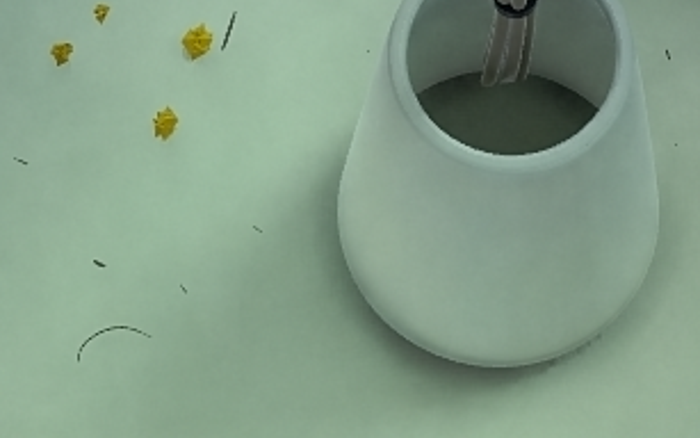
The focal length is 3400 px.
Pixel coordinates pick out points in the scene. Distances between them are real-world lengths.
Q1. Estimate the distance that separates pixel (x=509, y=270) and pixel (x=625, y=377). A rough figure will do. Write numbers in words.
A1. Eight centimetres.

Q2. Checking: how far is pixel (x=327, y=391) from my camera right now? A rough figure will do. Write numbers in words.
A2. Eighty-seven centimetres.

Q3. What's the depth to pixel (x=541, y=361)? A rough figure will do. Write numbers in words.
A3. Eighty-eight centimetres.

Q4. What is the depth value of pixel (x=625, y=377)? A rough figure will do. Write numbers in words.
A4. Eighty-seven centimetres.

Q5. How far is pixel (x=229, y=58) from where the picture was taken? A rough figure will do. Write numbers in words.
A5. Ninety centimetres.

